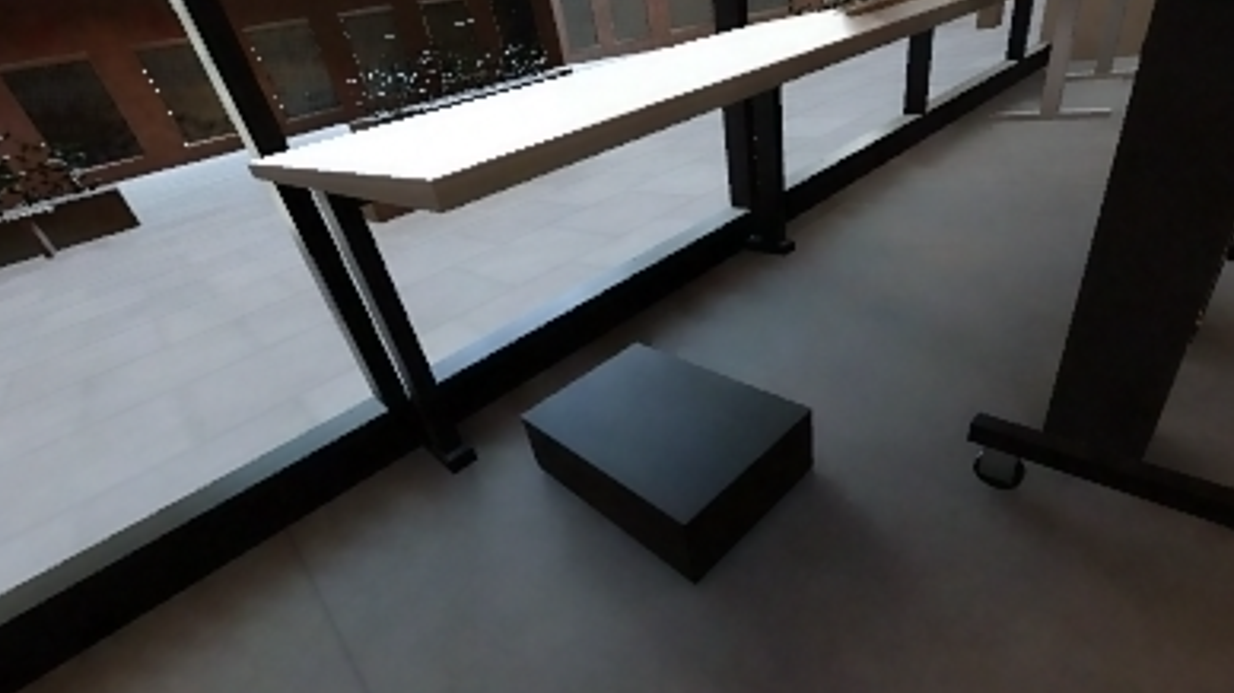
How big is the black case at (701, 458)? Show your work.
Actual size ≈ 50.3 cm
Edge pixels: (588, 373), (769, 509)
Size in pixels = √((769 − 588)² + (509 − 373)²) = 226 px
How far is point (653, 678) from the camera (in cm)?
81.5
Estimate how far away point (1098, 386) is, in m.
0.923
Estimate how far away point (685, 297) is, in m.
1.892
